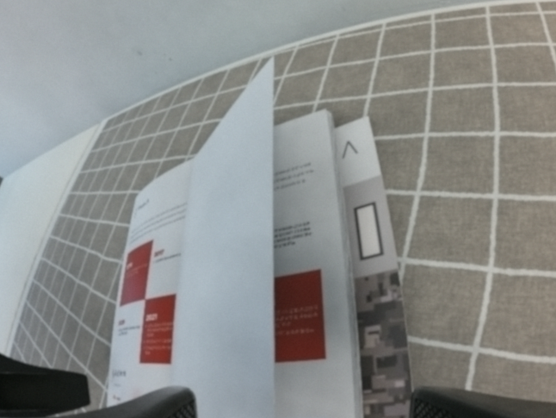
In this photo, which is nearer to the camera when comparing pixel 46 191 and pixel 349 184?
pixel 349 184

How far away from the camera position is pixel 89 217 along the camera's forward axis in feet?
1.347

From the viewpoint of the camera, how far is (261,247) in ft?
0.456

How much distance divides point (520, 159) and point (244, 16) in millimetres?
272

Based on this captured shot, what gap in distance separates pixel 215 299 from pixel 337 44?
0.771ft

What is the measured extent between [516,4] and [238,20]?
252mm

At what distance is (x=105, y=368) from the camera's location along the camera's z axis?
0.266m

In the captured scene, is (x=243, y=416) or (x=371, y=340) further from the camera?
(x=371, y=340)

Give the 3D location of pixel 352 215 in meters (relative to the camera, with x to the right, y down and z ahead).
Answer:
(0.042, 0.004, 0.195)

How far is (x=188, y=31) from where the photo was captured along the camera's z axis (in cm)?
33.5

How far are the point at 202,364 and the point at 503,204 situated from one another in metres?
0.171

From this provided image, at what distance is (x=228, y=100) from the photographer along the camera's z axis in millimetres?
332

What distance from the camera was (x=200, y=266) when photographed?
19.3 cm

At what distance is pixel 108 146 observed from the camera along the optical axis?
1.577 feet

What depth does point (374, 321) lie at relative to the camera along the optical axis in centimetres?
16.1

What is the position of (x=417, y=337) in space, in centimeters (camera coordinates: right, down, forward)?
(6.6, 6.1, 14.8)

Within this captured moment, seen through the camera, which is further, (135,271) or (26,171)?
(26,171)
